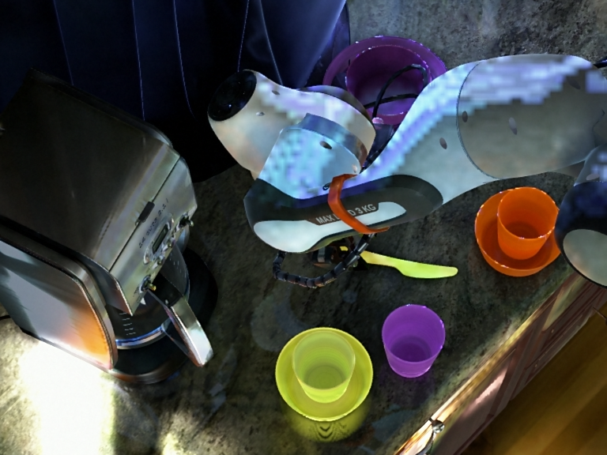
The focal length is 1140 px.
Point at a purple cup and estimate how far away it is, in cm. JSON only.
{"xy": [418, 341], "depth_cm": 146.6}
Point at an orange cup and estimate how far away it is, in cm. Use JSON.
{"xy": [540, 212], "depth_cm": 149.6}
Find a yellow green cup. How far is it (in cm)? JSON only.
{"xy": [326, 357], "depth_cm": 144.5}
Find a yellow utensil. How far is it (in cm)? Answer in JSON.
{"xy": [405, 268], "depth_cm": 151.0}
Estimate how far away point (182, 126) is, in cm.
159.2
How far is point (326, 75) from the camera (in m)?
1.64
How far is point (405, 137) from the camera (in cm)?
105.4
